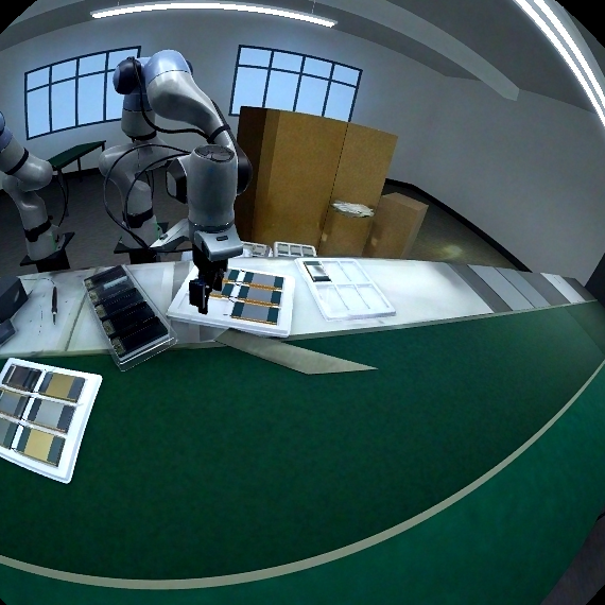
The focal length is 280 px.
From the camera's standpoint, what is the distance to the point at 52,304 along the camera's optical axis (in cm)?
61.1

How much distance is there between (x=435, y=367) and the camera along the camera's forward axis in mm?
734

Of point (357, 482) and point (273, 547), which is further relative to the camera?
point (357, 482)

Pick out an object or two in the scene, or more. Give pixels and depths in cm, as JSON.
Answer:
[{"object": "full white tray", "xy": [69, 457], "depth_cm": 34.3}, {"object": "dark grey box", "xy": [5, 305], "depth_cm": 51.3}, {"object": "brown cardboard boxes", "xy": [303, 161], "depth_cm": 200.1}, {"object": "clear plastic tray", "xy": [139, 355], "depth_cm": 56.5}]

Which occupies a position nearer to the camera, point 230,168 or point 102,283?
point 230,168

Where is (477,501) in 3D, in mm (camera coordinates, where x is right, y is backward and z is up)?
(393, -428, -433)

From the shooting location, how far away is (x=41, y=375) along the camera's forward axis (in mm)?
447

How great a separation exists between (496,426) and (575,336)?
1221 mm

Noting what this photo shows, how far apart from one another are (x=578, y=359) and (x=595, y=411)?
0.356 m

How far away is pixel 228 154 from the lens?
0.411 meters

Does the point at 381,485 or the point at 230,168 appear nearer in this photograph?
the point at 230,168

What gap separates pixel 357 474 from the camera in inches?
18.45

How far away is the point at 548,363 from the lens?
33.75 inches

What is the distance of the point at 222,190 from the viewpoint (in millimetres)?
427

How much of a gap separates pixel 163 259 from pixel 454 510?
2.457 meters

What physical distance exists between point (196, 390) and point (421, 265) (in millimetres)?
1093

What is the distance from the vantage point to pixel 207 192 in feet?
1.376

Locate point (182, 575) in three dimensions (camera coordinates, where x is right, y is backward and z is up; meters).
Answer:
(-0.189, -0.263, -0.429)
